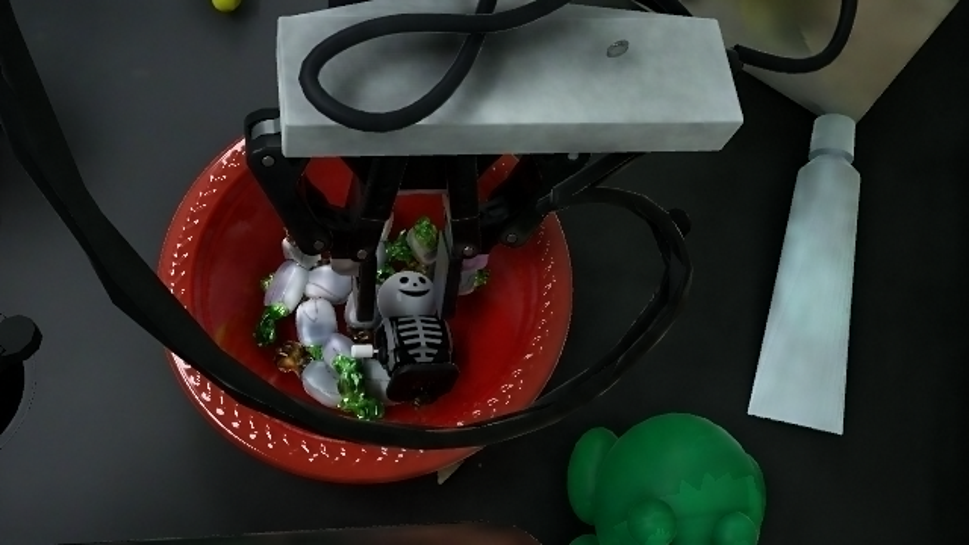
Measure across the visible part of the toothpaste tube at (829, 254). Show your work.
Physical size ~ 14.5 cm
Edge pixels: (794, 425), (853, 144)
Apparent size = sqrt((853 - 794)**2 + (425 - 144)**2) = 287 px
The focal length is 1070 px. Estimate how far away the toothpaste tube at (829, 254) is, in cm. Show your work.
Distance from the camera = focal length * physical size / apparent size = 1070 * 14.5 / 287 = 54.1 cm
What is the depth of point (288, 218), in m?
0.419
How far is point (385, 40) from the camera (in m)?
0.301
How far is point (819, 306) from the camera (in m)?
0.512
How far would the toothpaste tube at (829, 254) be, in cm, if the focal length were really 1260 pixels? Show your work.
Distance from the camera = focal length * physical size / apparent size = 1260 * 14.5 / 287 = 63.7 cm
